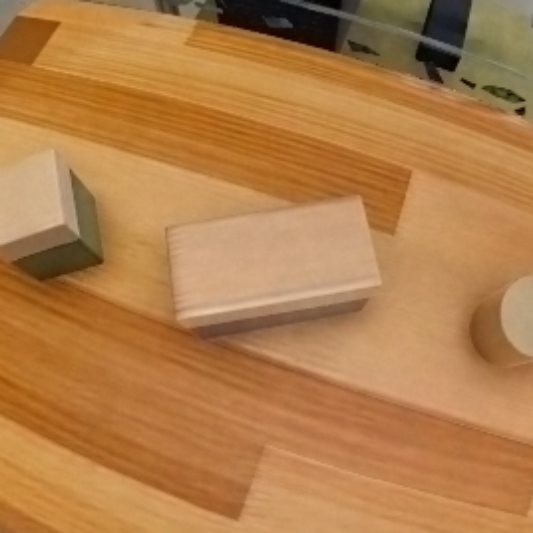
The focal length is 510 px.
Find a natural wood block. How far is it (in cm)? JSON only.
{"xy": [215, 279], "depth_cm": 14.5}
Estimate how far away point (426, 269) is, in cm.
19.3
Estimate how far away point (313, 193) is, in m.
0.201
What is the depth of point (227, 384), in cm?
18.0
